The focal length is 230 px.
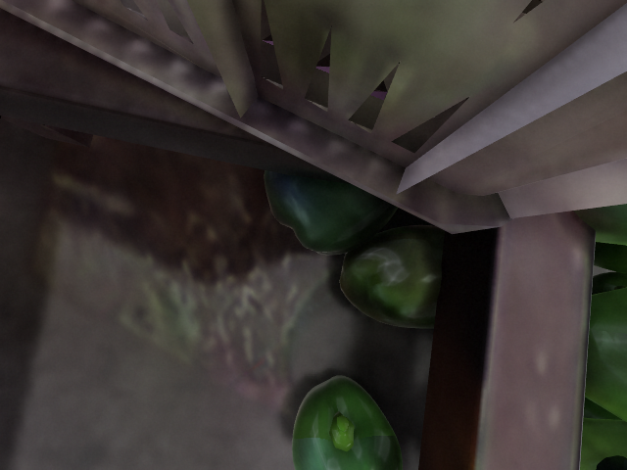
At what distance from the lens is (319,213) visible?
5.71 inches

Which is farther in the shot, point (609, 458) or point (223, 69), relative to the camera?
point (609, 458)

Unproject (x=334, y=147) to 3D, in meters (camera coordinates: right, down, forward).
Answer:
(0.008, -0.034, 0.088)

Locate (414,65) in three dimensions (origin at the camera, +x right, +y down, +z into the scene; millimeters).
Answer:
(22, -36, 48)

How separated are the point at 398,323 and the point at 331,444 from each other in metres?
0.091

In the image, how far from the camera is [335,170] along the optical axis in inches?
3.46

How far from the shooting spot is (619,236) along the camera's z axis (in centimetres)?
10.9

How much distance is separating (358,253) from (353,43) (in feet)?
0.464

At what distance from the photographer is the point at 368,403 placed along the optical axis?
16.9cm

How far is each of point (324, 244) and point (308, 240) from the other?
0.47 inches

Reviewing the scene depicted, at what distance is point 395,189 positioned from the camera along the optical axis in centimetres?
8.9

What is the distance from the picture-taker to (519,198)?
84 mm

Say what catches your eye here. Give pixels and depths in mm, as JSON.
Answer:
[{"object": "pepper", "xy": [336, 206], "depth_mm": 142}]

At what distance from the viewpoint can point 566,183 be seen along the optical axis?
69mm

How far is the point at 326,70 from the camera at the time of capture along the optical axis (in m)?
0.092

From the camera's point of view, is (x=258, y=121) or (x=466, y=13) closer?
(x=466, y=13)
